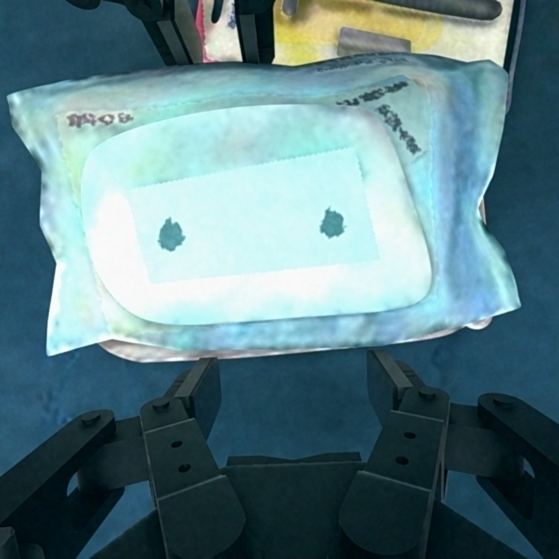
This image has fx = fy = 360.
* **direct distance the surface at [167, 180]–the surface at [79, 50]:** 176 mm.
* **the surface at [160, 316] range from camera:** 127 mm.
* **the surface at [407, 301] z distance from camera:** 129 mm.
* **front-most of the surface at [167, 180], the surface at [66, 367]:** The surface at [167, 180].
